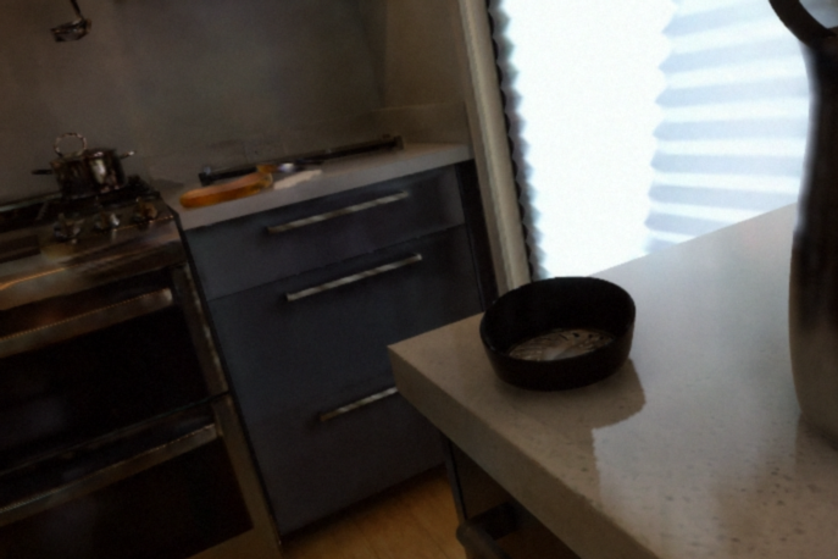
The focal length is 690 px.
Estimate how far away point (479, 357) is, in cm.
43.4
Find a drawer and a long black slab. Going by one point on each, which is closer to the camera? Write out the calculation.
Drawer: at (244, 255), depth ~ 150.1 cm
Long black slab: at (360, 147), depth ~ 186.7 cm
Comparison: 150.1 < 186.7
Closer: drawer
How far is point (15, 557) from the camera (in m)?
1.336
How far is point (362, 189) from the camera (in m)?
1.602
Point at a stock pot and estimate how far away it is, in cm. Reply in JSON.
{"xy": [90, 180], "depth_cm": 161.8}
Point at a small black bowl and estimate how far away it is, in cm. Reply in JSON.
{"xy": [555, 306], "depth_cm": 43.7}
